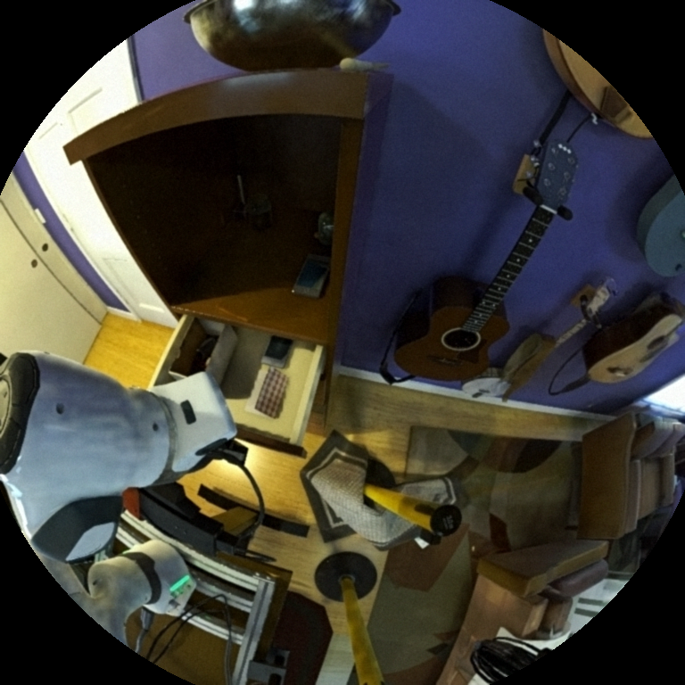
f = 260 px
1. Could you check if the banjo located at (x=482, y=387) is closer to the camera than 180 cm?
yes
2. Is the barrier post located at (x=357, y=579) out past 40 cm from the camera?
yes
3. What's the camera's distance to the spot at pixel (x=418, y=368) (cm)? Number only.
98.3
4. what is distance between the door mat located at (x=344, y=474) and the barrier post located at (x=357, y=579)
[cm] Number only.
64.1
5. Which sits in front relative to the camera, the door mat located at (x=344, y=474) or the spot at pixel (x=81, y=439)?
spot at pixel (x=81, y=439)
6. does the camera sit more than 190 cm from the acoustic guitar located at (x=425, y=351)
no
